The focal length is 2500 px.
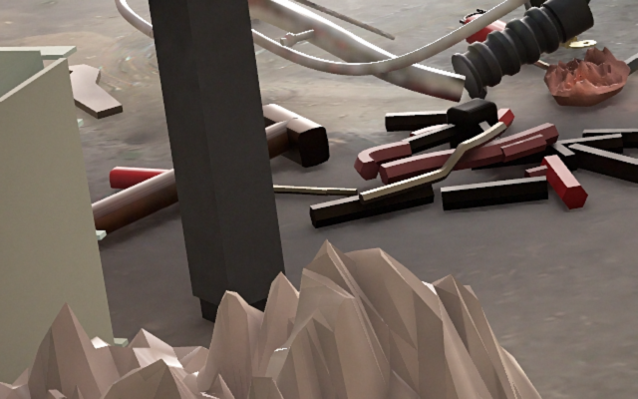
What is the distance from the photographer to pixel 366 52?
1751 millimetres

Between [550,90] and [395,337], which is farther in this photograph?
[550,90]

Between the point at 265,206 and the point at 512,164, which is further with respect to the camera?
the point at 512,164

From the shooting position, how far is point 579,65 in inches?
72.17

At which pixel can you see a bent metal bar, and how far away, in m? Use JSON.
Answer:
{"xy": [484, 139], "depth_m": 1.690}

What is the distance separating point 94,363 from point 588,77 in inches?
40.91

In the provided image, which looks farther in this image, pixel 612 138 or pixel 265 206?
pixel 612 138

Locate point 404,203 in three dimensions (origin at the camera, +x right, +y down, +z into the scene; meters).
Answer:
(0.057, 0.003, 1.671)

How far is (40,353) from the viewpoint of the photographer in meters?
0.844

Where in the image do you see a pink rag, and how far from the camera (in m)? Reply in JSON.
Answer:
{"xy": [581, 88], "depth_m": 1.816}

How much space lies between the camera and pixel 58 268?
958 mm

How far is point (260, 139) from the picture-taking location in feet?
4.890

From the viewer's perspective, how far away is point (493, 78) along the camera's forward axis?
1733mm

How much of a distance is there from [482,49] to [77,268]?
0.798 meters

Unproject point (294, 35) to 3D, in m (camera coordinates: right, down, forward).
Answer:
(-0.017, -0.117, 1.785)

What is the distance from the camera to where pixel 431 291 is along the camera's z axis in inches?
28.89

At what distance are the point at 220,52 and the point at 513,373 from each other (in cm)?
72.3

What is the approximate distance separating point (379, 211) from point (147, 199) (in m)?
0.159

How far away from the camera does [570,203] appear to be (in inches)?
64.37
